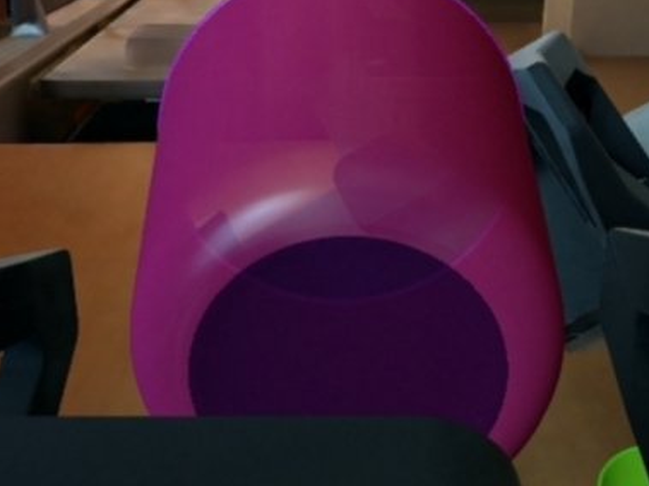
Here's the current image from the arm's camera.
| the point at [567, 233] ahead of fingertips along the gripper's pointing direction (cm) | 10.4 |
| pre-approach TCP alignment for the point at [603, 173] (cm; count right and down as positive) | 5.0, -0.2 |
| three-part TCP move to the point at [579, 456] (cm; positive means right and down and forward) | 13.7, 26.4, 28.0 |
| lateral gap from the jaws to the point at [567, 233] (cm; positive means right) | 6.4 |
| distance camera to the point at [603, 173] (cm) | 16.4 |
